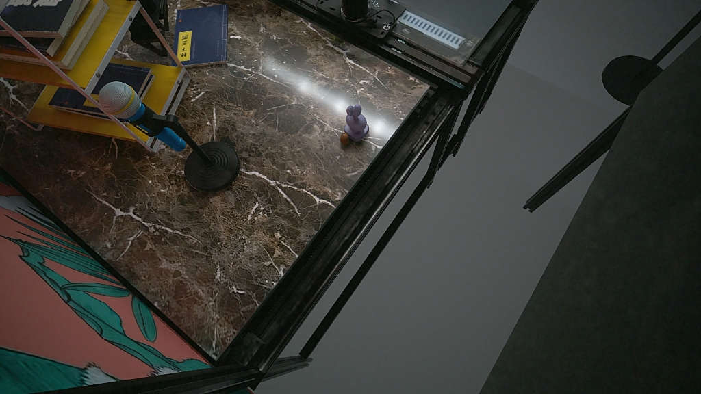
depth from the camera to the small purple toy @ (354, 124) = 736 millimetres
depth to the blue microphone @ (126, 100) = 541 millimetres
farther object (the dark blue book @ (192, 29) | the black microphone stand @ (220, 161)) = the dark blue book
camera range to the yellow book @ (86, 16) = 628 millimetres
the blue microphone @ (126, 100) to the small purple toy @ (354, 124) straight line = 388 millimetres
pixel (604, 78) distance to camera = 1697 millimetres
